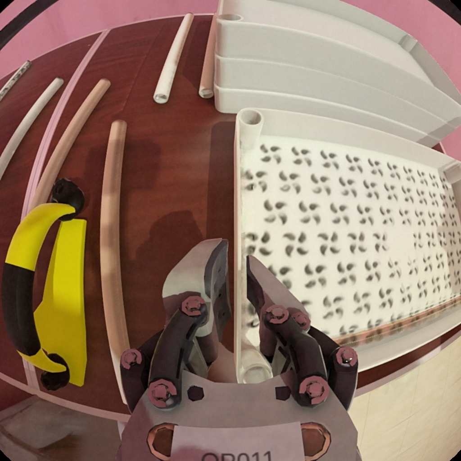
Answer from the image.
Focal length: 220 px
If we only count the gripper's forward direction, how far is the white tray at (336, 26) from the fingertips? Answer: About 0.190 metres.
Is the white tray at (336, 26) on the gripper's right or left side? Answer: Right.
